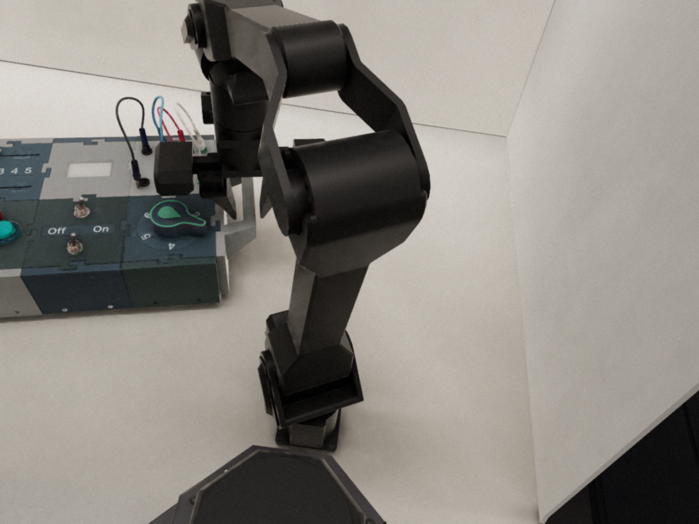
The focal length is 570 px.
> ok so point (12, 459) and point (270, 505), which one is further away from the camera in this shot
Point (12, 459)
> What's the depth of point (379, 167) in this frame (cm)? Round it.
29cm
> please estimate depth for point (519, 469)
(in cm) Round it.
60cm
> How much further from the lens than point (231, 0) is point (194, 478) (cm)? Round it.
13cm
